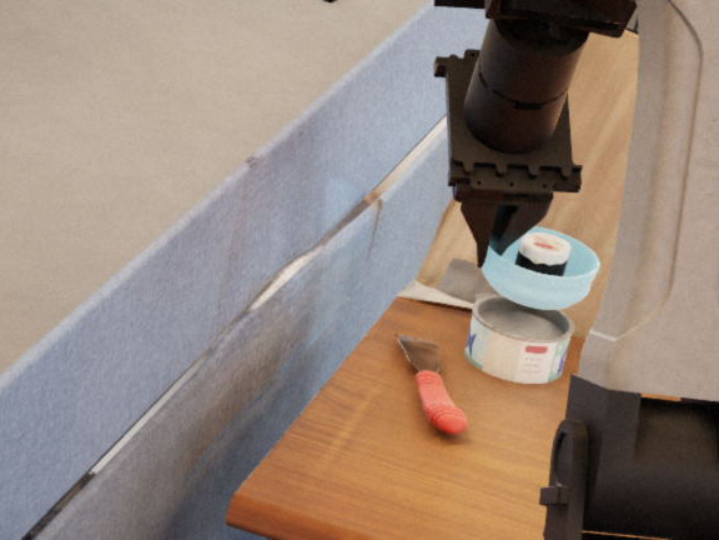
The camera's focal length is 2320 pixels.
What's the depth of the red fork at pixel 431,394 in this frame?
Around 141 cm.

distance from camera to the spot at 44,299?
I'd say 142 cm.

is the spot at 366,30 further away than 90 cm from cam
yes

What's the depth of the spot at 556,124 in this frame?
Estimated at 140 cm.

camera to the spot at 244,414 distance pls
Close to 147 cm.

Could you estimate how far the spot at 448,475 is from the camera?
The camera is 134 cm from the spot at 448,475.

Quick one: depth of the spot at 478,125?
It's 138 cm away.

